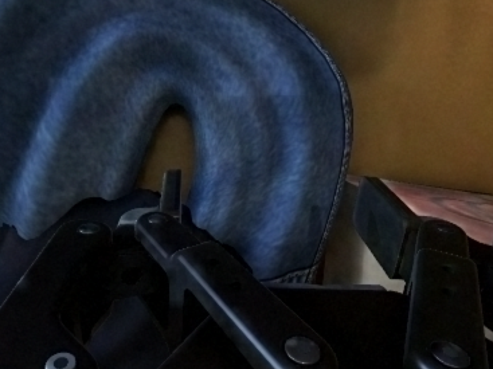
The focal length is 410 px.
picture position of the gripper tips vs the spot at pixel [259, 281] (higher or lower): Higher
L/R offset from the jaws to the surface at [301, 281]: 0.033 metres to the right
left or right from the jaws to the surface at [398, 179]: Right
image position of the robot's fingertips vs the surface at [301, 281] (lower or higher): Higher
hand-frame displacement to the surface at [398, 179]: 0.110 metres to the right, 0.041 metres down and 0.102 metres forward
